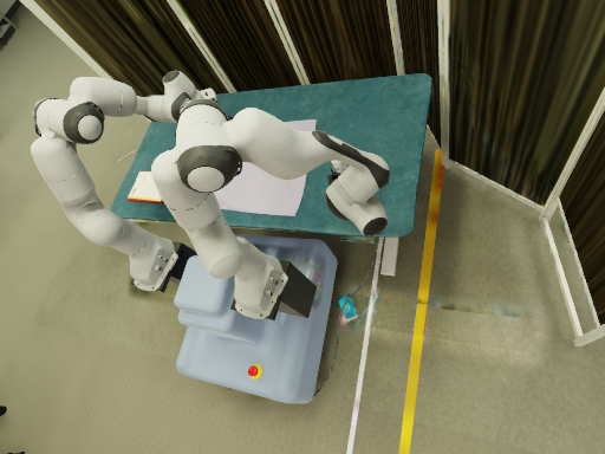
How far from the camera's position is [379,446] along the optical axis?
60.57 inches

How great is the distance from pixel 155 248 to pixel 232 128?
0.84 m

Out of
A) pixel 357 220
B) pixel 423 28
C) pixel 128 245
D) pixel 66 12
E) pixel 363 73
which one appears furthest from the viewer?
pixel 363 73

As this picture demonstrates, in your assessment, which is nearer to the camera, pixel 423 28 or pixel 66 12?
pixel 423 28

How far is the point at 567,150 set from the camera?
1.27 m

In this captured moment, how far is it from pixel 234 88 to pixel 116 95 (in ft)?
4.83

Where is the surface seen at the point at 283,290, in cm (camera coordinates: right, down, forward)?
(-6.7, 21.6, 122.4)

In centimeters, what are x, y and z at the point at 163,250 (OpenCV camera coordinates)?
(-54.0, 9.0, 139.1)

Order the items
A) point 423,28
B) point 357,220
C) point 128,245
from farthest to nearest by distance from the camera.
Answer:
point 423,28
point 128,245
point 357,220

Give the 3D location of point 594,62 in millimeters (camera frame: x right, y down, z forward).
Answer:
(796, -449, 973)

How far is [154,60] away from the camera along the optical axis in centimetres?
194.9

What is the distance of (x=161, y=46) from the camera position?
77.00 inches

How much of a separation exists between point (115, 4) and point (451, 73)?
1.58 metres

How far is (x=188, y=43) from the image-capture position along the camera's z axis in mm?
2081

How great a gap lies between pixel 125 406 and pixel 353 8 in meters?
2.46

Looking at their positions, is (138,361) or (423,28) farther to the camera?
(138,361)

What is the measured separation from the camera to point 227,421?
1.80 meters

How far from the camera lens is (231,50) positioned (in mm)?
2122

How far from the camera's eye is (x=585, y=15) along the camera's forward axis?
0.90m

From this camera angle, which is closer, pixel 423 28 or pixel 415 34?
pixel 423 28

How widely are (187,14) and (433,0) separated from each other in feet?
4.47

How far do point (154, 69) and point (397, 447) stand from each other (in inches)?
87.38

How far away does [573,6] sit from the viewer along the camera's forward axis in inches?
35.71
